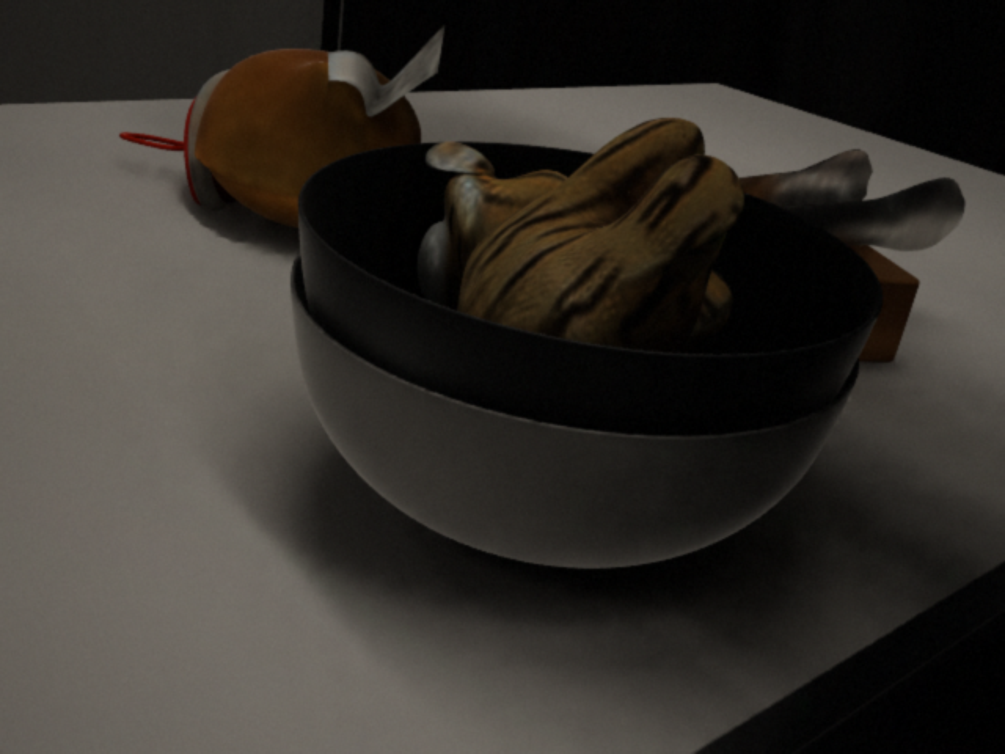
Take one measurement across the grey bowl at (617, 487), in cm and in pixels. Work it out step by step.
Real span ≈ 13.7 cm
Opposite edges: (304, 387), (798, 480)
Span in the image = sqrt((798 - 304)^2 + (480 - 387)^2) = 503 px
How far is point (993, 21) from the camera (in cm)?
109.1
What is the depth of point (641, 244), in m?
0.273
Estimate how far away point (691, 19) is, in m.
1.356
